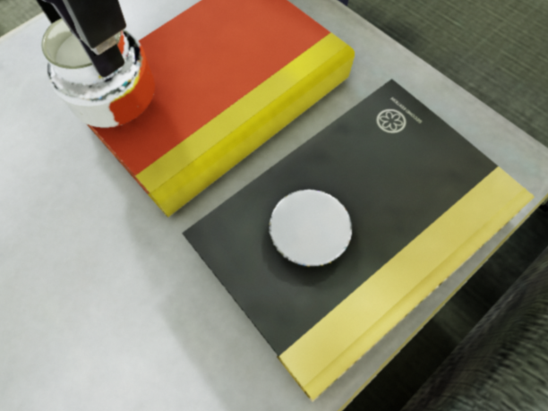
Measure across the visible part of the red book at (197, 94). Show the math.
True span: about 24.3 cm
Endpoints: (115, 158), (303, 12)
Span in the image = sqrt((303 - 115)^2 + (158 - 12)^2) = 238 px
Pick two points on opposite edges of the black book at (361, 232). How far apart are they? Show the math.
True span: about 15.9 cm
Endpoints: (289, 153), (423, 299)
Span in the image = sqrt((423 - 289)^2 + (299 - 153)^2) = 198 px
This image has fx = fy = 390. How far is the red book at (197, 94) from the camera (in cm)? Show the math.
Distance = focal length * true span / span in the image = 390 * 24.3 / 238 = 39.8 cm
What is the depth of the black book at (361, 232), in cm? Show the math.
Distance = focal length * true span / span in the image = 390 * 15.9 / 198 = 31.3 cm
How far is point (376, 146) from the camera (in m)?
0.335
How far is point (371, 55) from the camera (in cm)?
43.1
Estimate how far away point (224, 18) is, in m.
0.403
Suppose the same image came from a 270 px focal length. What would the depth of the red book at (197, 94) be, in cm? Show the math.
Distance = focal length * true span / span in the image = 270 * 24.3 / 238 = 27.6 cm
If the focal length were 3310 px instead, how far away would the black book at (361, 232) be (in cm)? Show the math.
Distance = focal length * true span / span in the image = 3310 * 15.9 / 198 = 265.8 cm
